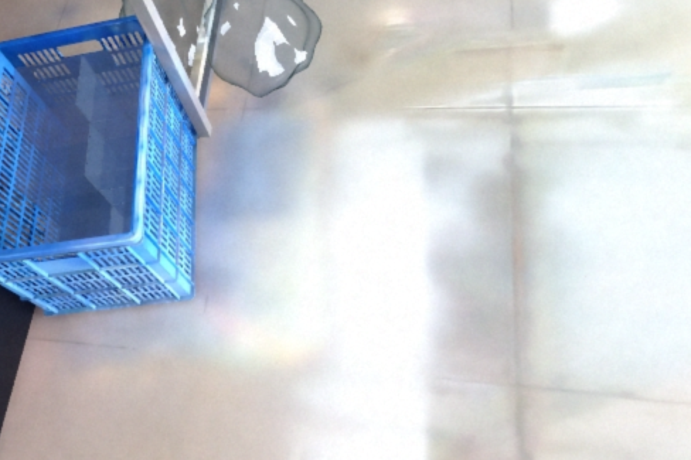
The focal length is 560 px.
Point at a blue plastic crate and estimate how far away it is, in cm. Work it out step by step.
Location: (172, 272)
Opposite edges: (70, 27), (70, 312)
Size in the image = 312 − 27 = 285 px
Actual size ≈ 77.6 cm
Depth = focal length × actual size / size in the image = 560 × 77.6 / 285 = 152.5 cm
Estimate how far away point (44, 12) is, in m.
2.154
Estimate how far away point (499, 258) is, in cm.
141.4
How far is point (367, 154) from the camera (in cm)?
161.2
